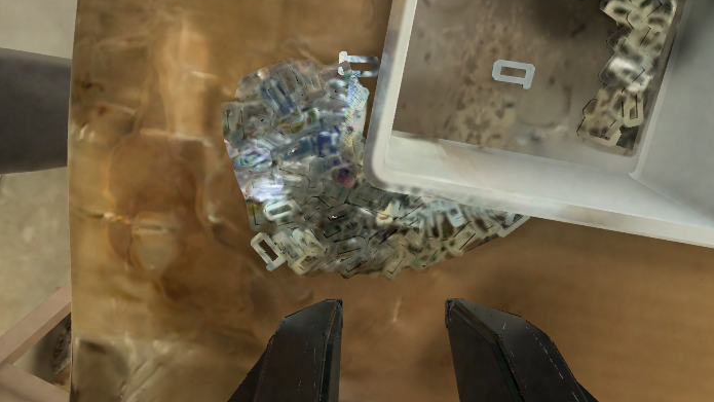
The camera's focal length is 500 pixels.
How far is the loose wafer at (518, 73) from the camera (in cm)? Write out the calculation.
True size ≈ 1.2 cm
Opposite edges: (492, 66), (533, 77)
Size in the image = sqrt((533 - 492)^2 + (77 - 66)^2) = 42 px
Depth = focal length * true size / size in the image = 500 * 1.2 / 42 = 14.3 cm
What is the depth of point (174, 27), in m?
0.14
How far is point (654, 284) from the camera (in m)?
0.16
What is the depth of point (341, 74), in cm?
14.1
